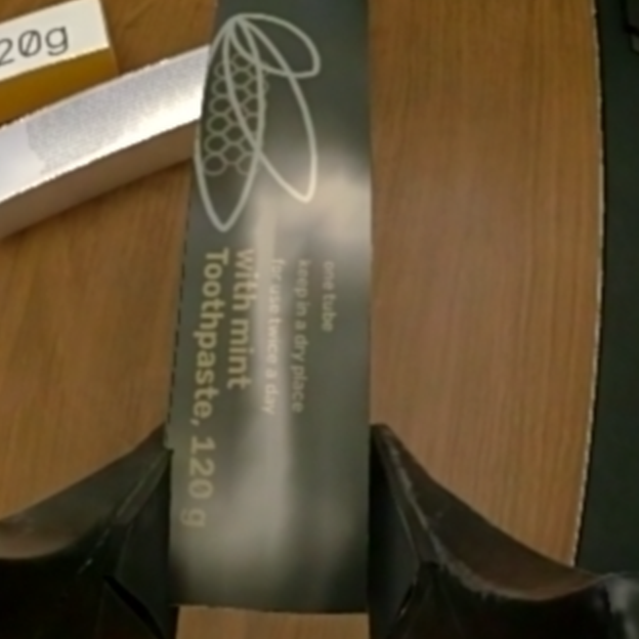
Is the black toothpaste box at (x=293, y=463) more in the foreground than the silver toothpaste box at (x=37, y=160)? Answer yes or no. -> Yes
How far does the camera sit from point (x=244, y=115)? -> 13.7cm
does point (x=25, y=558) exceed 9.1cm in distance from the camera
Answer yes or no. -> No
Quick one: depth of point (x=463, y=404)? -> 32.3cm
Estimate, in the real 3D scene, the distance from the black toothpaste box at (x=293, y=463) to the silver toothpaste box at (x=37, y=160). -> 25.1cm
